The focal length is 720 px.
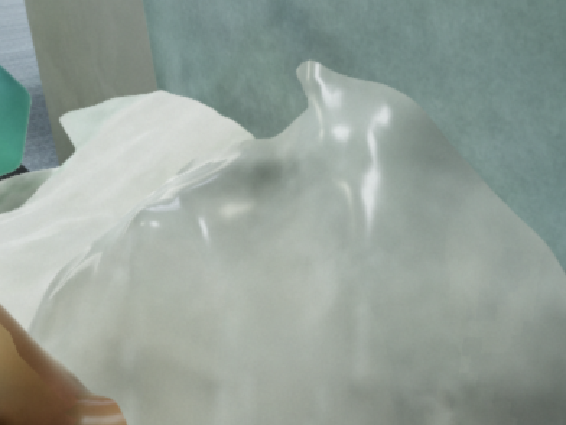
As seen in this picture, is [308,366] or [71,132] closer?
[308,366]

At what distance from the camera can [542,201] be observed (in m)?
0.259

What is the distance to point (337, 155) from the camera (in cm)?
20.7

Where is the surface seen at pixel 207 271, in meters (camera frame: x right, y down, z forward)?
(-0.022, 0.017, 0.211)

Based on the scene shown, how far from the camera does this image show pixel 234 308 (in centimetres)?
20.8

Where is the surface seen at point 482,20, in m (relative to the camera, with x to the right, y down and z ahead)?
(0.072, -0.069, 0.251)

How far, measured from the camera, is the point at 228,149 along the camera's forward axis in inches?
9.59

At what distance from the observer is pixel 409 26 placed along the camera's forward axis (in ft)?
0.925

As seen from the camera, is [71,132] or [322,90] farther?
[71,132]

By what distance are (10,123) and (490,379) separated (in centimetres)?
29.2

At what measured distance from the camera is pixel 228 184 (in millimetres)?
222

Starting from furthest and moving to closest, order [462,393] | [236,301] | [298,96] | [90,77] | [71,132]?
[90,77]
[71,132]
[298,96]
[236,301]
[462,393]

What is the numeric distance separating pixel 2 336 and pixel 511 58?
18.4 centimetres

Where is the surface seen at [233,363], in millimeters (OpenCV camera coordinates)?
(-14, 43, 206)

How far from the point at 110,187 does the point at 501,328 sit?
21.4 cm

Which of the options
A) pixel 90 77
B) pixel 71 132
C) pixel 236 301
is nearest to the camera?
pixel 236 301

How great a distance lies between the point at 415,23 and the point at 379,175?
103mm

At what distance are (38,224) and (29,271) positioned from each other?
5.3cm

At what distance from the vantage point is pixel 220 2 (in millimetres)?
396

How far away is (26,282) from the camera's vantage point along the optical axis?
0.943ft

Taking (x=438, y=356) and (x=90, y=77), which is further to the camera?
(x=90, y=77)

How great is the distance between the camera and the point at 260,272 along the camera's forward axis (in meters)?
0.208

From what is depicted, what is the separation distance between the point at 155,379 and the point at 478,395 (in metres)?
0.090
